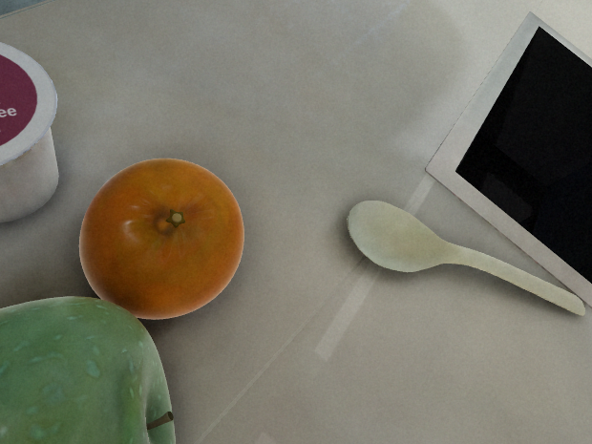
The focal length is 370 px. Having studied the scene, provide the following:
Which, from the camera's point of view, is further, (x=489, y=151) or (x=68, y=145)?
(x=489, y=151)

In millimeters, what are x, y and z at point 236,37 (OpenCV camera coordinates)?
(-35, -109, 212)

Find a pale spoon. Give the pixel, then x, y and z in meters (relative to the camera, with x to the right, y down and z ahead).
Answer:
[392, 248], at (0.048, 0.012, 0.183)

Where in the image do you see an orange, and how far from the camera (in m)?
(175, 231), 0.110 m

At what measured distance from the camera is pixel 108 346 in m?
0.082

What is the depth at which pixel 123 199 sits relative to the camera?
4.27 inches

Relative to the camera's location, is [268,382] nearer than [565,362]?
Yes

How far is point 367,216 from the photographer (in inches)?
7.15

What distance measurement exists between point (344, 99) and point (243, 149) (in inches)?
3.03

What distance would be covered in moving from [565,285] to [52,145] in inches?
10.19

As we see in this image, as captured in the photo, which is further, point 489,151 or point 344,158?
point 489,151

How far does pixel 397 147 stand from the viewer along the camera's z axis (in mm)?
217

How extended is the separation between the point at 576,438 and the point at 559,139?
0.355 metres

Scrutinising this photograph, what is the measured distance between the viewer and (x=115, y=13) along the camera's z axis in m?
0.191

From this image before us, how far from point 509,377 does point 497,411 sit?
17mm

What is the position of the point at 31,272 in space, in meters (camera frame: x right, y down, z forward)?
(-0.091, 0.017, 0.133)

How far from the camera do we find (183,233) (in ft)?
0.364

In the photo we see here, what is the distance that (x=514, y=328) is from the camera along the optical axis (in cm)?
19.0

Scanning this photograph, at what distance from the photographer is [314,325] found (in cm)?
15.7
